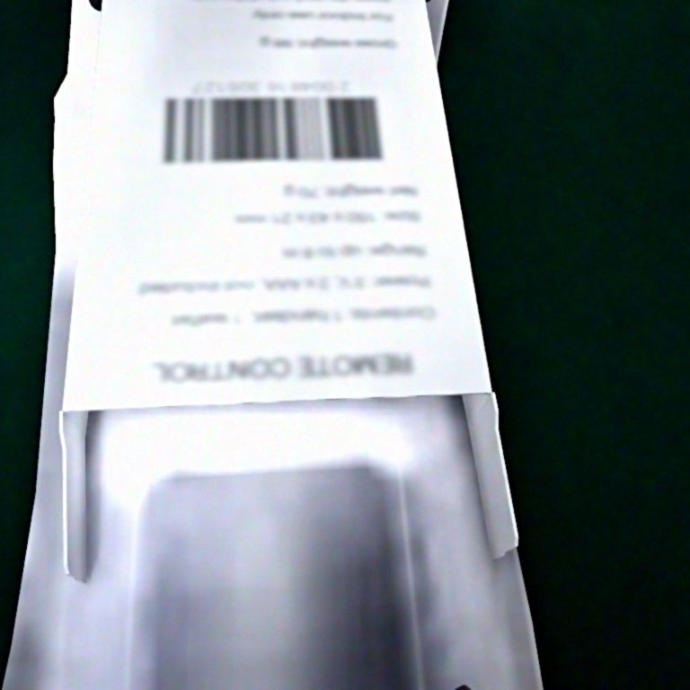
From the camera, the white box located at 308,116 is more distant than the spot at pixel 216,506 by 2.4 cm.
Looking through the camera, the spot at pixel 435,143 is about 12.5 cm away.
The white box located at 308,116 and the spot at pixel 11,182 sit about 6.8 cm from each other.
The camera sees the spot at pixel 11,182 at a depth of 15.1 cm.
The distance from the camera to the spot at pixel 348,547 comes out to 10.0 cm.
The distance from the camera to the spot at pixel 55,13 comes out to 17.3 cm.
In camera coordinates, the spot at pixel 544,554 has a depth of 12.5 cm.
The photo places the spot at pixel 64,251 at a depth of 12.6 cm.
